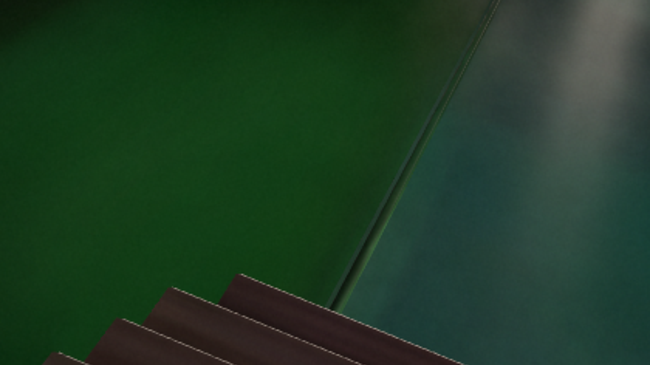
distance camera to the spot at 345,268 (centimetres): 26.2
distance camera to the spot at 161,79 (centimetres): 32.7
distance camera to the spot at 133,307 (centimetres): 23.8
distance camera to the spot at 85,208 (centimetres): 26.7
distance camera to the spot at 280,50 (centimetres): 35.8
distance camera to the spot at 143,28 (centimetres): 35.2
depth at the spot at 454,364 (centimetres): 11.6
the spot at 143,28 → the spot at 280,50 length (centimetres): 4.9
